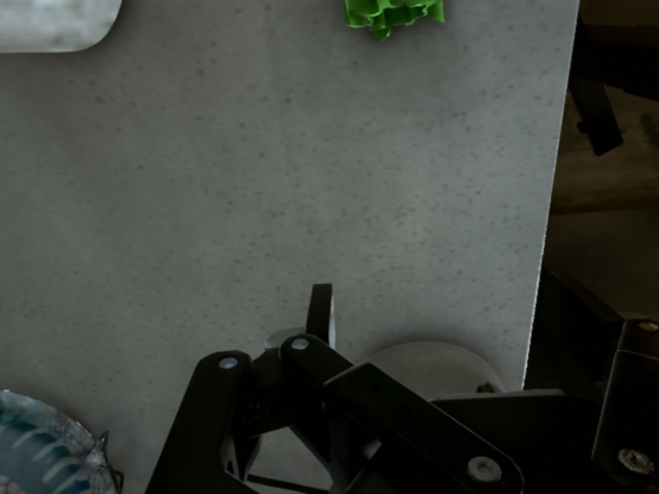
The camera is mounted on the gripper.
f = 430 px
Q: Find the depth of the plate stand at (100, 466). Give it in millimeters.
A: 459 millimetres
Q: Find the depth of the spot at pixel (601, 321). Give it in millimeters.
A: 121 millimetres
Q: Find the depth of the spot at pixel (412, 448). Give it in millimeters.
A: 75 millimetres
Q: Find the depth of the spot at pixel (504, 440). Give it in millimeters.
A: 83 millimetres
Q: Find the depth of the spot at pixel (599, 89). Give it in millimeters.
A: 1070 millimetres
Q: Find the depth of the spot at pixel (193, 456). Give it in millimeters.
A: 82 millimetres
